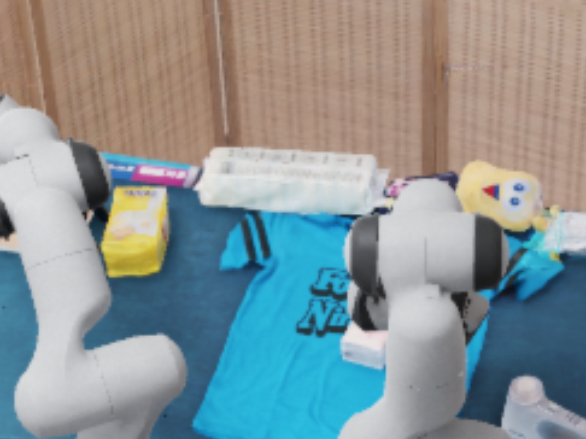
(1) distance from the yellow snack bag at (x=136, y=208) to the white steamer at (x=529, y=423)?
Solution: My estimate is 0.85 meters.
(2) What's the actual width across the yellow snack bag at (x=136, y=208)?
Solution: About 0.12 meters.
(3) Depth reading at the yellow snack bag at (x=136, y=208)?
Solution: 3.63 meters.
